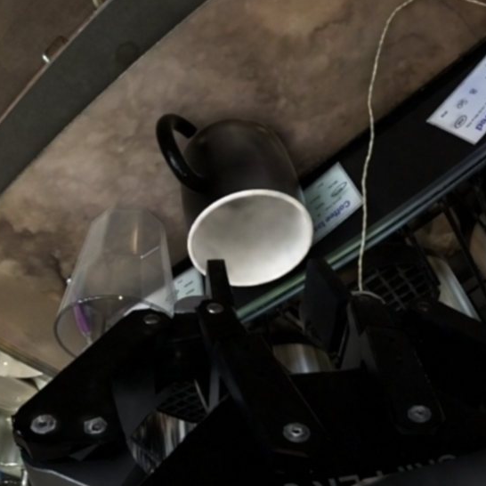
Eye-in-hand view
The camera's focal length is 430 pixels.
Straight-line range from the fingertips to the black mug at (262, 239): 0.156 m.
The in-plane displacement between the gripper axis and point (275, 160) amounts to 0.028 m right and 0.030 m up.
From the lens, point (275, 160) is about 0.279 m away.
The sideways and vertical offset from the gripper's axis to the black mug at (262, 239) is 0.027 m right and 0.035 m down.
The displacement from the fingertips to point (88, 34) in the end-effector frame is 0.099 m left, 0.117 m up and 0.149 m forward.
